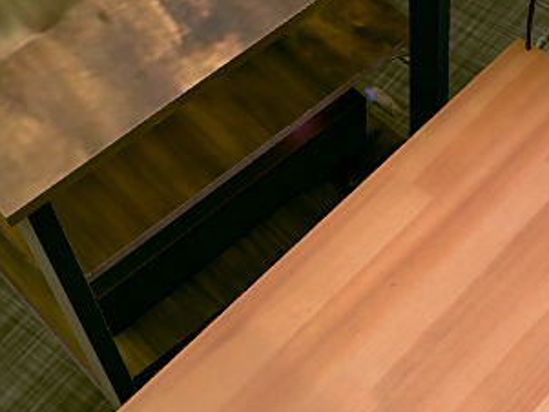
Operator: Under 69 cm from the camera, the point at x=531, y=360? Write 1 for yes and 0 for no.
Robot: 0
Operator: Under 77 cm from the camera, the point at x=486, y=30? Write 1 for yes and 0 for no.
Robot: 0
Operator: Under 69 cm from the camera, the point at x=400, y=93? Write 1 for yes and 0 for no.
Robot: 0
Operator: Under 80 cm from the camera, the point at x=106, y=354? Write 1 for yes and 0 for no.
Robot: 0
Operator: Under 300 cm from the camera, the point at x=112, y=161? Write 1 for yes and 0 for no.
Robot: 1
